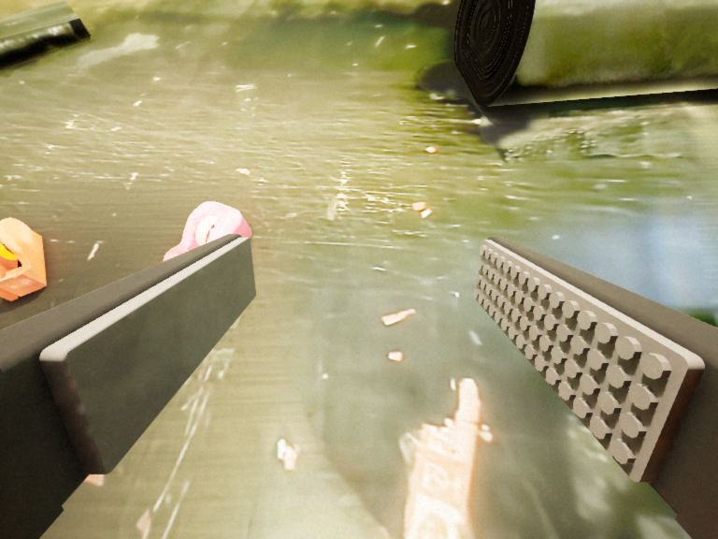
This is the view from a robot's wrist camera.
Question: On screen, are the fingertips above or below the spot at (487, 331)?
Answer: above

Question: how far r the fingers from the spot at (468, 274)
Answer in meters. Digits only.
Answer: 0.287

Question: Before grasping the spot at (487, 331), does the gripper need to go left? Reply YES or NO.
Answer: NO

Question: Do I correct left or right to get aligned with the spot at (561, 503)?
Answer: right

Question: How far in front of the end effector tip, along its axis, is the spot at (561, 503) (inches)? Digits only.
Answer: 2.9

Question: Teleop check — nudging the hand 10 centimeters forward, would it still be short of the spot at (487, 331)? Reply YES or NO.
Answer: YES

